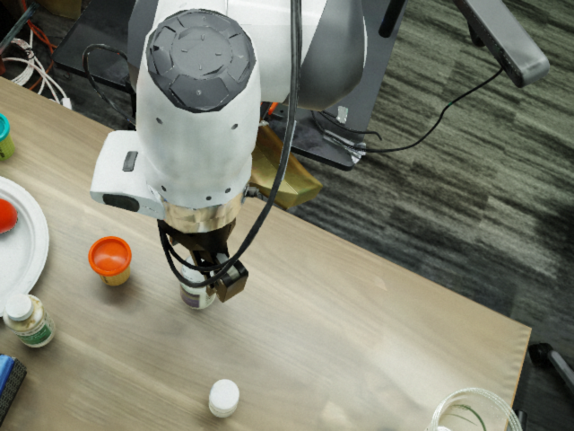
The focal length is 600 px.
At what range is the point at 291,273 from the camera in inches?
31.84

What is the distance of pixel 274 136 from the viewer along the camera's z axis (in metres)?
0.577

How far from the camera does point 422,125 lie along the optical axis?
7.601ft

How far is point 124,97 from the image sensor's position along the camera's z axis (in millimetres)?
2191

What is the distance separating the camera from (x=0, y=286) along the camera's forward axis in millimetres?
746

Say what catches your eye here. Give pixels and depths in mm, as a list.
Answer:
- office chair (535, 352): 1918 mm

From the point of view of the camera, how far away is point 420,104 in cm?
236.2

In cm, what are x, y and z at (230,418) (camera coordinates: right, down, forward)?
(-6.8, 24.1, 71.3)

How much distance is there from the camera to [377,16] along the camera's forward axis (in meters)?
1.277

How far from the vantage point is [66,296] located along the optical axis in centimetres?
75.4

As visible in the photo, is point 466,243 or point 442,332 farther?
point 466,243

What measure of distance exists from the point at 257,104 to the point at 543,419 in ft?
5.908

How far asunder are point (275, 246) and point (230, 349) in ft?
0.507

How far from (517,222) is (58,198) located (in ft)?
5.827

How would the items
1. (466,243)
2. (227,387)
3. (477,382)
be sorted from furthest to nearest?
(466,243) > (477,382) > (227,387)

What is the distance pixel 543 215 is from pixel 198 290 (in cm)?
182.1

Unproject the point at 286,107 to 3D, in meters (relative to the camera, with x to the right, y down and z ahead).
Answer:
(-0.001, -0.201, 1.117)

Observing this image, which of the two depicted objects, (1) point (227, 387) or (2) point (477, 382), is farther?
(2) point (477, 382)
